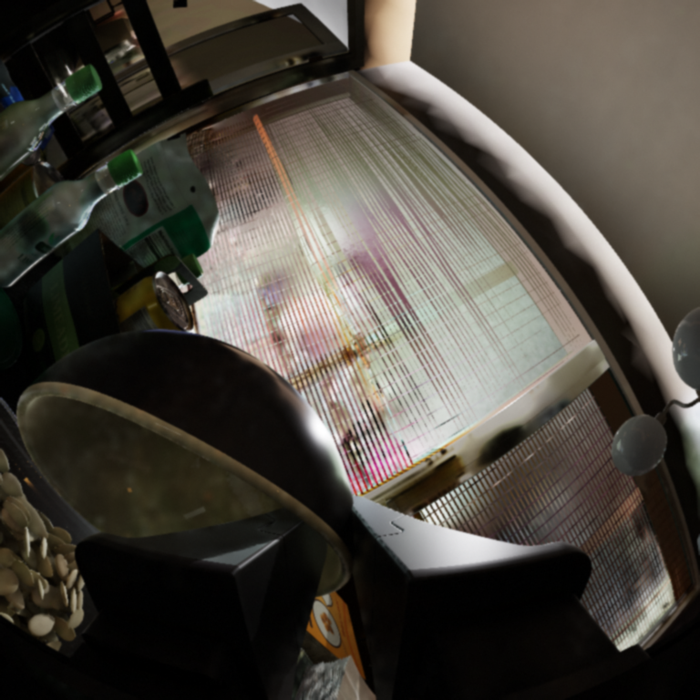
Q: Distance from the jaw tips to the green capped bottle at (69, 214) along the approach axis? I need it in inches.
A: Something like 3.7in.
Q: Is the target, the green capped bottle at (69, 214), left or right of where the fingers are?
A: left
Q: you need to point at the green capped bottle at (69, 214) - up or down in your camera picture?
A: Looks like up.
